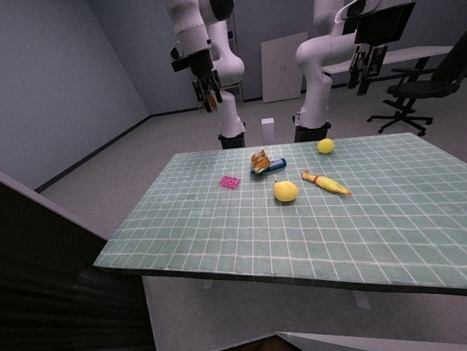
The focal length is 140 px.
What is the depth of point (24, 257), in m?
0.364
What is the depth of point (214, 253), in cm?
39.9
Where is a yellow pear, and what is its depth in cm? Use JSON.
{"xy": [282, 189], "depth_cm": 44.6}
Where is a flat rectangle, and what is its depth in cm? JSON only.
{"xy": [228, 179], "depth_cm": 61.4}
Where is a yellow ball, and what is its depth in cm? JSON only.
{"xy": [328, 144], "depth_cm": 59.4}
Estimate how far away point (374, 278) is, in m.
0.302
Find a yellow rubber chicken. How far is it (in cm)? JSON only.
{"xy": [333, 187], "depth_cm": 46.4}
